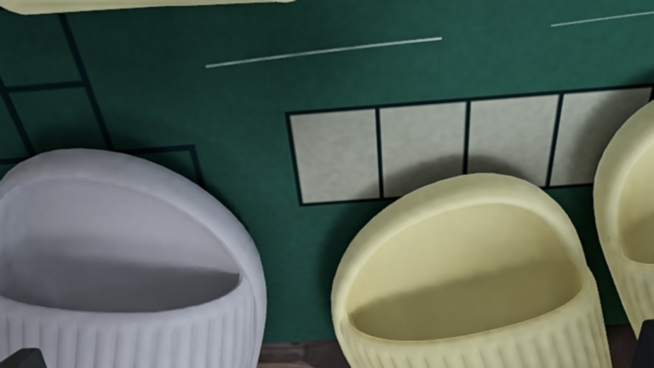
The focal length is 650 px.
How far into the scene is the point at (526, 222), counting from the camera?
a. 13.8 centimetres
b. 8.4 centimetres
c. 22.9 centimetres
c. 22.9 centimetres
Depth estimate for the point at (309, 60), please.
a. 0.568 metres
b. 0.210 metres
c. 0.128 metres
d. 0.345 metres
b. 0.210 metres
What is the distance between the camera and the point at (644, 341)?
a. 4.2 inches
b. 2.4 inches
a. 4.2 inches
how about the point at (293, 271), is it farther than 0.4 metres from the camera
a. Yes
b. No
b. No
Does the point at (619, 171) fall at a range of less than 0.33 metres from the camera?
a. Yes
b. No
a. Yes
